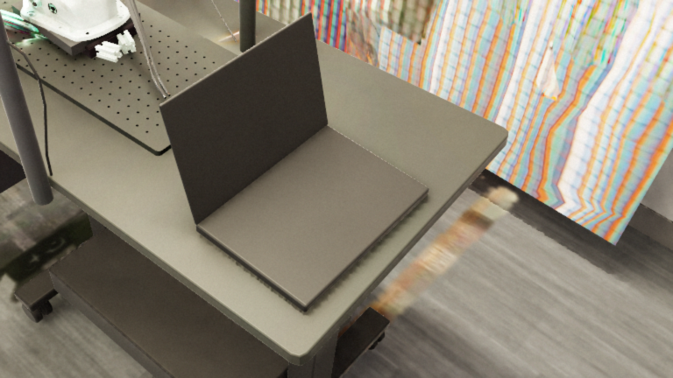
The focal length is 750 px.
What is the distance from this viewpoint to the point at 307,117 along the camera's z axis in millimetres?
1365

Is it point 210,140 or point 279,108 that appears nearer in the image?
point 210,140

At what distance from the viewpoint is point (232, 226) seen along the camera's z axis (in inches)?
48.75

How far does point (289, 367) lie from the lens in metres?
1.691

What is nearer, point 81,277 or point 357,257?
point 357,257

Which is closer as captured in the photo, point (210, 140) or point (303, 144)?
point (210, 140)

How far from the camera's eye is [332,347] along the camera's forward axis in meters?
1.647

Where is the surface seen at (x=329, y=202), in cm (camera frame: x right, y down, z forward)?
(-1.1, 2.3, 129.2)

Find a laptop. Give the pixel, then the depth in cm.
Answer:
(237, 194), 128.6 cm

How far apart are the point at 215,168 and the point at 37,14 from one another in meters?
0.585

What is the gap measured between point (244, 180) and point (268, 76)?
18.2 cm

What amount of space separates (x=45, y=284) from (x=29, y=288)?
0.038m

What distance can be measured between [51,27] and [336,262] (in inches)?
29.96

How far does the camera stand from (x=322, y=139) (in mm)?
1395

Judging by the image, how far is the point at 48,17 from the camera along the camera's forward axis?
1501 mm

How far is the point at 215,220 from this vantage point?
1.243 meters

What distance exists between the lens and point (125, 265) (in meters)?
1.874

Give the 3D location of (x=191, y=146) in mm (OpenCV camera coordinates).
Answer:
(-224, -66, 1164)
